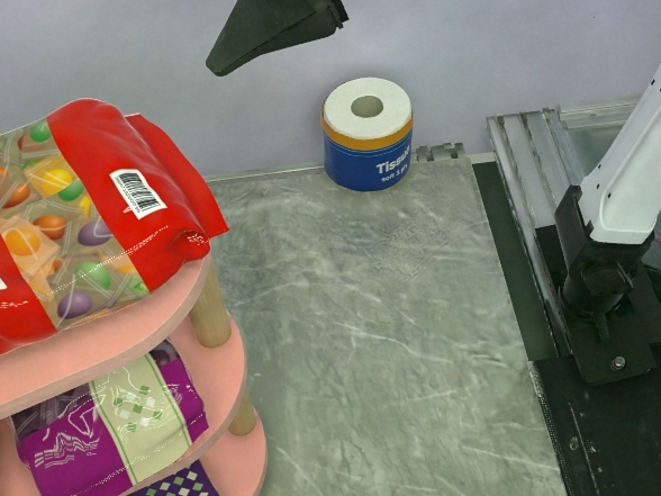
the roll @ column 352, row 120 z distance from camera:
0.980m
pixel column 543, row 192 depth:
1.041m
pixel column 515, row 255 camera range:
1.039m
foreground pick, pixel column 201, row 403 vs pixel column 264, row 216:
pixel column 201, row 403
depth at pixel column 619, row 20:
1.014m
